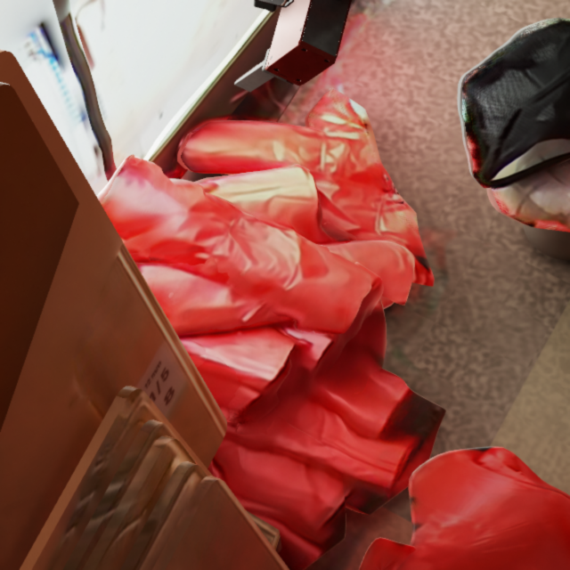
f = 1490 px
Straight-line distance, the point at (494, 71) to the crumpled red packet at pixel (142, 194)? 0.47 m
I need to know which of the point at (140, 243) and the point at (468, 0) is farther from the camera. The point at (468, 0)
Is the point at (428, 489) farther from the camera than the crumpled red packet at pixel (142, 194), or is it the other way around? The crumpled red packet at pixel (142, 194)
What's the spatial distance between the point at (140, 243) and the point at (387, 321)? 0.37 m
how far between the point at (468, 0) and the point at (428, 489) 0.99 m
